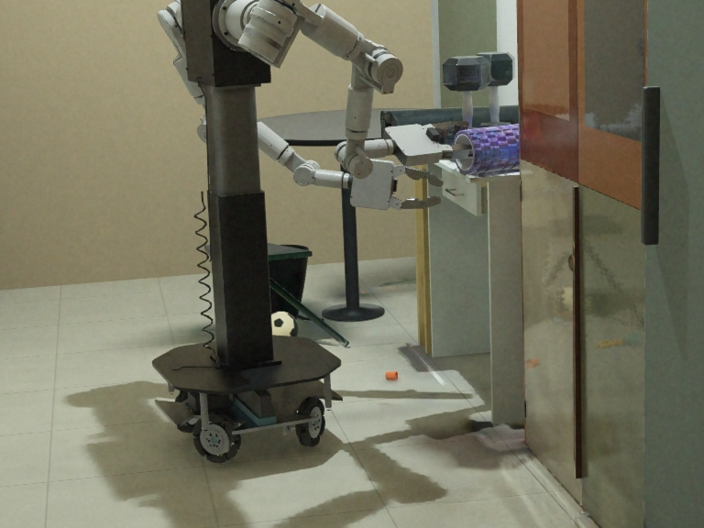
Question: I want the depth gap: how far behind the point at (625,111) is the point at (495,159) in m? Leave out the unit.
Answer: 1.05

Question: What's the distance from my viewpoint to the cabinet near (558,79) in m? Leave out the unit.
Answer: 3.49

Question: The point at (244,82) or the point at (430,188), which one's closer?
Answer: point at (244,82)

Question: the depth at the black dumbbell near (456,76) in m? Leave out the unit.
Answer: 4.26

Question: What's the camera depth reading for the point at (358,465) in m? Leave out the unit.
Answer: 3.96

Question: How far is the cabinet near (558,79) from the point at (430,188) in m? Leave out the unit.
Answer: 1.39

